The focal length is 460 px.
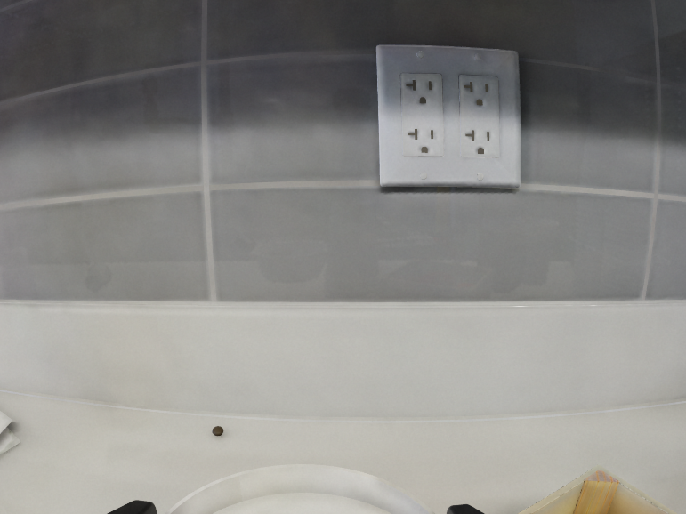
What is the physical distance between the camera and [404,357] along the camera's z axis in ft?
1.267

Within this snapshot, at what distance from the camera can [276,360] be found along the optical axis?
15.41 inches

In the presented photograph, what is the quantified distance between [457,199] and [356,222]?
0.279 feet

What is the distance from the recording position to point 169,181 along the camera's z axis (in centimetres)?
37.1

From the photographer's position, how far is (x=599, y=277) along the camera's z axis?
376 mm

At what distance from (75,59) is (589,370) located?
1.826 feet

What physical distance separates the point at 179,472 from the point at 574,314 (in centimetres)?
35.6

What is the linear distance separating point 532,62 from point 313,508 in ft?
1.205

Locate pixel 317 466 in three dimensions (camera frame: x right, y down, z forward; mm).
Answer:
(-6, 48, 98)

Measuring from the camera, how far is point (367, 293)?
1.270ft

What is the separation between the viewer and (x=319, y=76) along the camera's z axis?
349mm

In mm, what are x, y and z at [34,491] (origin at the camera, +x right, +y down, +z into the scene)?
(-235, 177, 265)

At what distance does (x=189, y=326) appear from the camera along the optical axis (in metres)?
0.388

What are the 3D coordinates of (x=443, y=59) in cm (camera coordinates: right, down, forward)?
(8.0, -15.6, 33.6)

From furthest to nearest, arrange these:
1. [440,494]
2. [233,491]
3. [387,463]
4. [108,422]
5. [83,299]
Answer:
1. [83,299]
2. [108,422]
3. [387,463]
4. [440,494]
5. [233,491]

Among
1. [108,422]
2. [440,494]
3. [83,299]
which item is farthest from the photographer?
[83,299]

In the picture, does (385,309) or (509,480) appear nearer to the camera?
(509,480)

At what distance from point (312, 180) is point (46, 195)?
0.258 m

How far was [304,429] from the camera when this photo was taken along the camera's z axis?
1.251 feet

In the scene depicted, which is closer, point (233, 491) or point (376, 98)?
point (233, 491)

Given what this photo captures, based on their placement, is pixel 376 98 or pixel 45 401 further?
pixel 45 401

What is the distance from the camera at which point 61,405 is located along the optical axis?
1.291ft

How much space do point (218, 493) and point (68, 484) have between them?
289 mm
